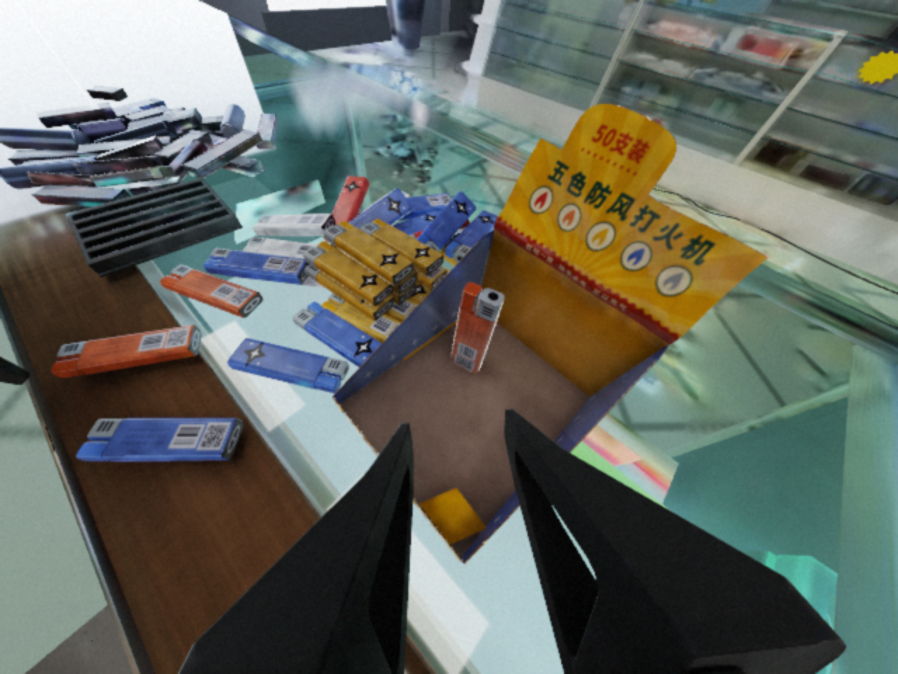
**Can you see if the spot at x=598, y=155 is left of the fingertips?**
no

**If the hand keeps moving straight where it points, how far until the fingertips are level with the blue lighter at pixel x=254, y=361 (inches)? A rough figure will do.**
4 in

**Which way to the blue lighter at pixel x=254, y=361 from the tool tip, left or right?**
left

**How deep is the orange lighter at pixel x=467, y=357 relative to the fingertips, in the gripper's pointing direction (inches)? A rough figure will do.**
4 in

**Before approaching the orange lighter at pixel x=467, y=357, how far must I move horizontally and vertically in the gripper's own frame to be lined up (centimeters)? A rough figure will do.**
2 cm to the right; 3 cm down

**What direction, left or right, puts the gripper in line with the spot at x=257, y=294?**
left

